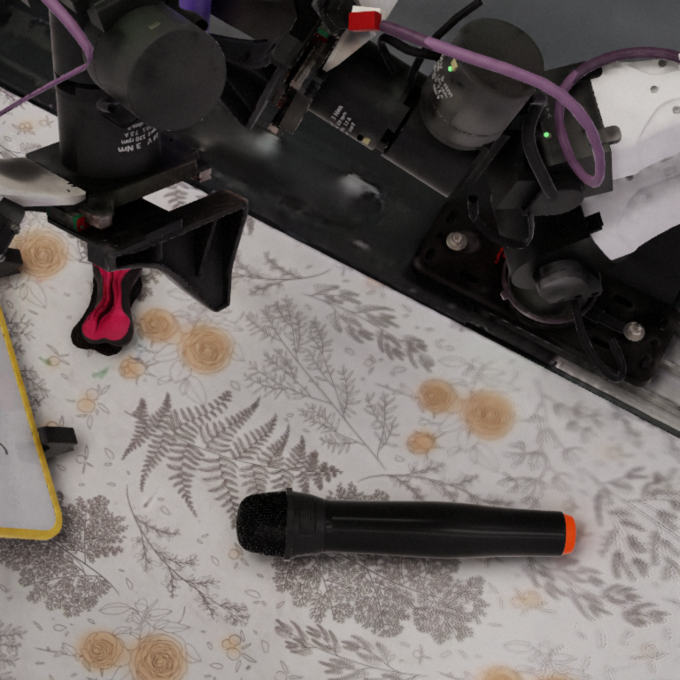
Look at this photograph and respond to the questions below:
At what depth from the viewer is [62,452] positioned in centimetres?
138.6

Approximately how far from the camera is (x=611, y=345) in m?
1.411

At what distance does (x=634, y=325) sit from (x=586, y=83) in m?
0.280

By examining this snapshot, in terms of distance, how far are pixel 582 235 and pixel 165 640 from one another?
403mm

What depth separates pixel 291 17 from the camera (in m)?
1.204

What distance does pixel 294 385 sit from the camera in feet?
4.666

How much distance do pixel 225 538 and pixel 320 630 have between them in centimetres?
9.5

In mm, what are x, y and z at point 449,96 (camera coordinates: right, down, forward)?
(64, -143, 1129)

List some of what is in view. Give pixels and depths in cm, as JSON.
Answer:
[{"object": "whiteboard stand", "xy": [63, 439], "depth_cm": 136.5}, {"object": "black microphone", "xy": [493, 528], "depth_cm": 134.9}]

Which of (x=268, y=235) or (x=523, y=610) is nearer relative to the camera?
(x=523, y=610)

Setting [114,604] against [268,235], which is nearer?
[114,604]

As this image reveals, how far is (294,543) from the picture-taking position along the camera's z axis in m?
1.331

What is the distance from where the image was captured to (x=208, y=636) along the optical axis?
1343 millimetres

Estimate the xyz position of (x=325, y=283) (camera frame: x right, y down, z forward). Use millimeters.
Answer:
(-11, -43, 1457)

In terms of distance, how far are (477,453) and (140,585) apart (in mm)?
264

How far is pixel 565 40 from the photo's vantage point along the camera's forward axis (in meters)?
1.562

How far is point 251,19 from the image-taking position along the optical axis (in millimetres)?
1228
